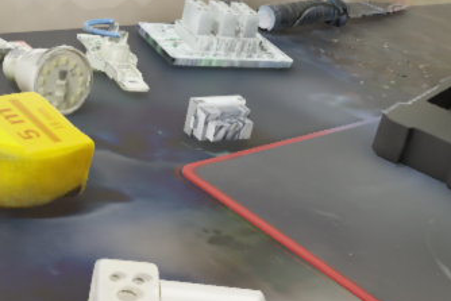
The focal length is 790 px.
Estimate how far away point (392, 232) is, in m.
0.48
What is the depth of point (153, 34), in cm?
67.0
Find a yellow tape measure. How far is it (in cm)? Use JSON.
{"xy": [3, 168], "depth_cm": 38.8}
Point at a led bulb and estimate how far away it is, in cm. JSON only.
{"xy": [66, 81], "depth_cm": 51.2}
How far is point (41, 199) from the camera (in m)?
0.41
